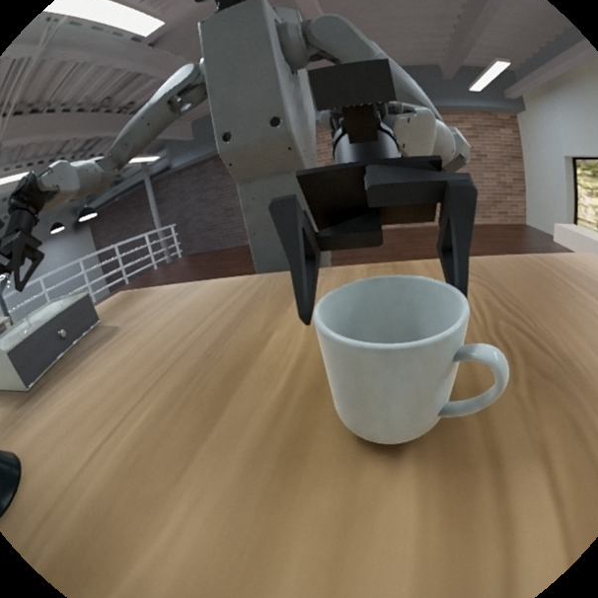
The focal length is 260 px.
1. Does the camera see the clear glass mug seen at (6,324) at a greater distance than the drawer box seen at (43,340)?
No.
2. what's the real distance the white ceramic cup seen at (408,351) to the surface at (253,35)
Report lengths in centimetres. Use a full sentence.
The segment joining the white ceramic cup seen at (408,351) and the surface at (253,35) has a length of 69.7 centimeters.
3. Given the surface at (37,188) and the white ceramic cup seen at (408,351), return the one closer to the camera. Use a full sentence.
In the comparison between the surface at (37,188) and the white ceramic cup seen at (408,351), the closer to the camera is the white ceramic cup seen at (408,351).
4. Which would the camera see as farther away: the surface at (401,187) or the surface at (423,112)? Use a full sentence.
As for the surface at (401,187) and the surface at (423,112), the farther away is the surface at (423,112).
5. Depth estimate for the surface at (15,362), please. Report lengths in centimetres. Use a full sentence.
The surface at (15,362) appears at a camera distance of 20.8 centimeters.
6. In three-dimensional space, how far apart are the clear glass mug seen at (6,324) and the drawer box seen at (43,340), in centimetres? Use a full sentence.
As the crow flies, the clear glass mug seen at (6,324) to the drawer box seen at (43,340) is 7.3 centimeters.
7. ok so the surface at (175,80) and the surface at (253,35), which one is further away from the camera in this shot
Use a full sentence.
Depth comparison of the surface at (175,80) and the surface at (253,35): the farther is the surface at (175,80).
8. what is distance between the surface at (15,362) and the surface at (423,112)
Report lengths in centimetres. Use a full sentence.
The actual distance between the surface at (15,362) and the surface at (423,112) is close to 62.9 centimeters.
